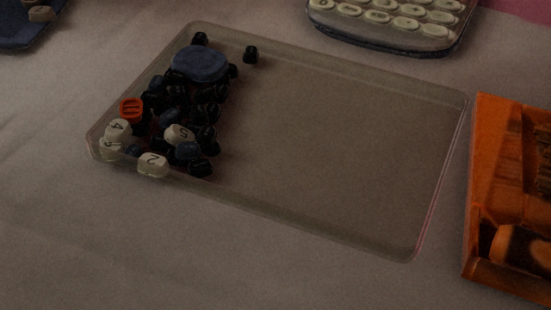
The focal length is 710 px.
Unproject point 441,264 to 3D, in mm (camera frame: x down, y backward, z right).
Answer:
(36, -230, 54)

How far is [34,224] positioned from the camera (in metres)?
0.235

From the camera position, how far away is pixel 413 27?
0.310 metres

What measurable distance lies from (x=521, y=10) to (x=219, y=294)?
220mm

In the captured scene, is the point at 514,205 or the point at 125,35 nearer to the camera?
the point at 514,205

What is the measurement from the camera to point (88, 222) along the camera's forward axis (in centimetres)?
23.7

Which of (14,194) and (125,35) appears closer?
(14,194)

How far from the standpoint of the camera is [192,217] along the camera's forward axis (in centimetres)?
24.0

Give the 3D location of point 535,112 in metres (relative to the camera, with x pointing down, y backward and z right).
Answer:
(-0.016, -0.272, 0.100)

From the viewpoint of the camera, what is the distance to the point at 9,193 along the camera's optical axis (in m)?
0.244

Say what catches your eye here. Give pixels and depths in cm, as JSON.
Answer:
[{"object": "dark blue key", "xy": [170, 116], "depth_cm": 26.1}, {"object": "clear plastic tray", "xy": [353, 131], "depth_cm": 27.2}, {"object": "small black key", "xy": [144, 129], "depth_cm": 26.3}, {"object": "beige button", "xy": [48, 15], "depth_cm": 31.3}]

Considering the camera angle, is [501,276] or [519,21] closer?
[501,276]

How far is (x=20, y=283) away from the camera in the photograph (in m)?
0.218

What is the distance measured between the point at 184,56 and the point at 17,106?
0.068 meters

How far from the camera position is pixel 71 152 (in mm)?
260

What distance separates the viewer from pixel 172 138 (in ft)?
0.833

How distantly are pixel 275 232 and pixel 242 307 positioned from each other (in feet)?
0.106

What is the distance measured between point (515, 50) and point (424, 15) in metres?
0.044
